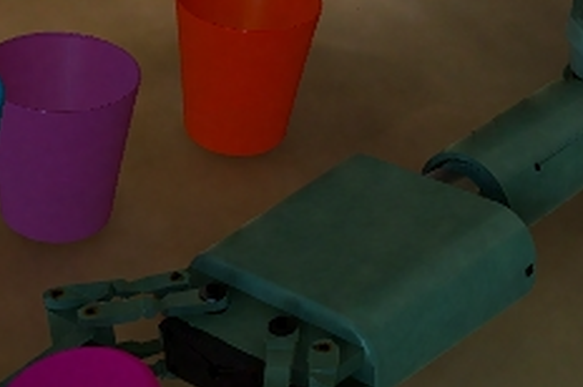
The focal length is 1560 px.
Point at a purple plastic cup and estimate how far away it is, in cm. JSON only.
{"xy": [56, 131], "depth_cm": 72.1}
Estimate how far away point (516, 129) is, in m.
0.641
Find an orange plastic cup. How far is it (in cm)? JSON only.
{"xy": [260, 18], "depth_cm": 86.4}
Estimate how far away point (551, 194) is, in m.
0.641
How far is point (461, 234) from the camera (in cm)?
58.1
